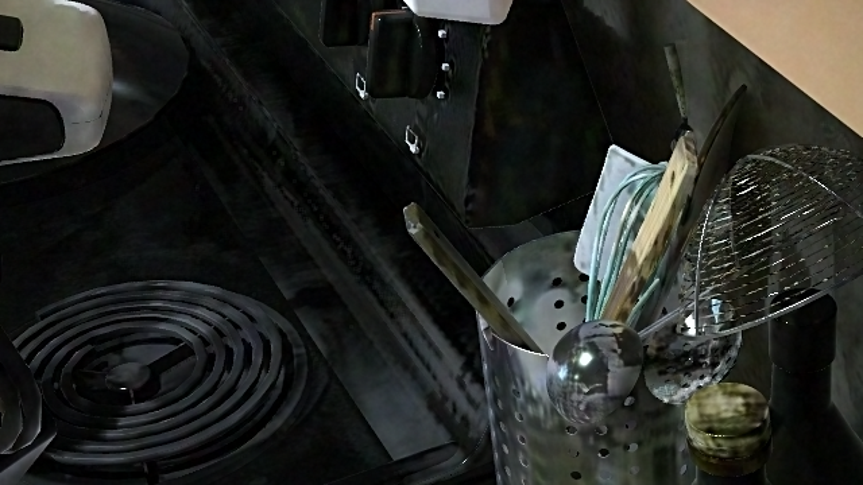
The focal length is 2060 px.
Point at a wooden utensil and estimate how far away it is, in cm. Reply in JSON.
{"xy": [452, 260], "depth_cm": 103.4}
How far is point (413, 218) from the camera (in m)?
1.02
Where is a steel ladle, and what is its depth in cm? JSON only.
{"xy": [612, 357], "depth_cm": 98.9}
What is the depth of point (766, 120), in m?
1.04
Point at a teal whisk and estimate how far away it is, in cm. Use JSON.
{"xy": [619, 249], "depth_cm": 111.2}
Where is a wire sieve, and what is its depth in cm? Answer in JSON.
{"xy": [761, 152], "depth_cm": 92.2}
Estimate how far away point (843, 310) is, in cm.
102.0
